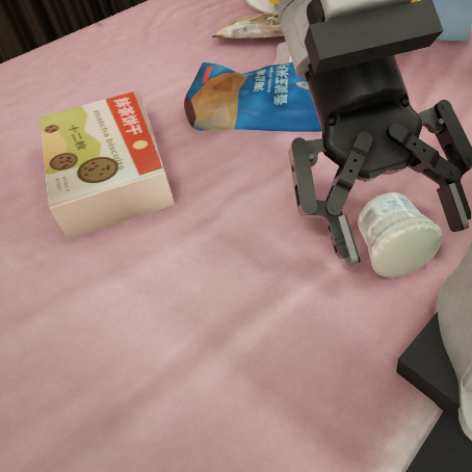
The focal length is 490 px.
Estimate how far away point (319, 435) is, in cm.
31.3
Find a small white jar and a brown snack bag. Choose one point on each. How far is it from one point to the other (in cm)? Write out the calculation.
Small white jar: at (425, 239), depth ≈ 37.8 cm
Brown snack bag: at (258, 29), depth ≈ 68.7 cm
Difference across the image ≈ 29.6 cm
Depth difference = 68.7 - 37.8 = 30.9 cm
Straight-line distance = √(difference across the image² + depth difference²) = √(29.6² + 30.9²) = 42.8 cm
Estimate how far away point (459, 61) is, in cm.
63.5
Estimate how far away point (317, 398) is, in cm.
33.0
